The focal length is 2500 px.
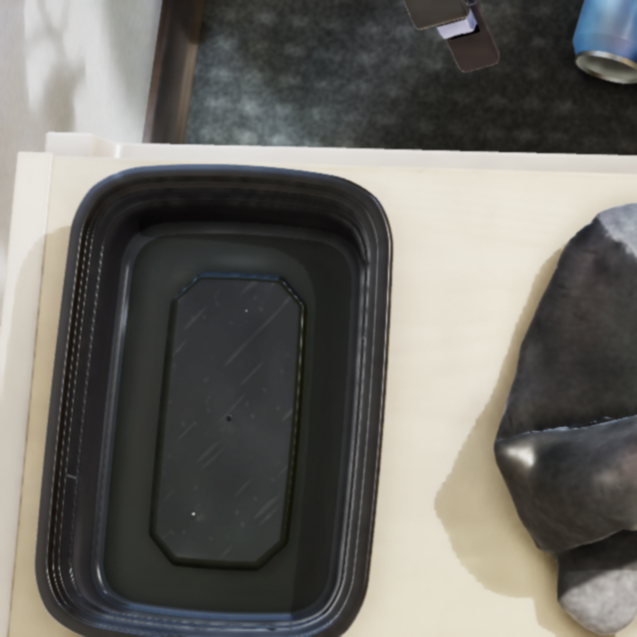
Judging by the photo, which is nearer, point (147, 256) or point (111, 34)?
point (147, 256)

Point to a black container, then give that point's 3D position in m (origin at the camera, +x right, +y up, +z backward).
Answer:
(216, 506), at (-0.047, -0.087, -1.155)

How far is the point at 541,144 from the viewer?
1943mm

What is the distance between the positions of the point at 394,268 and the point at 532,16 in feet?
2.726

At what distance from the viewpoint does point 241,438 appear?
1.162m

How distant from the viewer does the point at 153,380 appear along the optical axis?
117.5cm

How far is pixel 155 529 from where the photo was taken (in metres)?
1.156

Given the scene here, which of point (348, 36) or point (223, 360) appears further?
point (348, 36)

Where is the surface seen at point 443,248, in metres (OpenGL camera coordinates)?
(0.059, 0.033, -1.176)

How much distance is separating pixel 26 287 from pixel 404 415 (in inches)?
7.55

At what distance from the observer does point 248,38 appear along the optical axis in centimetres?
199.3

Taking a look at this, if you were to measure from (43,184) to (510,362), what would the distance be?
24.1cm

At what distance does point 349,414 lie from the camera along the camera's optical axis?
116.0cm

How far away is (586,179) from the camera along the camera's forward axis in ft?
3.855

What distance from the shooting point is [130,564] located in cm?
115.6

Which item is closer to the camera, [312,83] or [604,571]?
[604,571]

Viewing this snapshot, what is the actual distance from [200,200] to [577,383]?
195 millimetres

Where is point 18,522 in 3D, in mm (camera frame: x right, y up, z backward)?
(-140, -95, -1166)
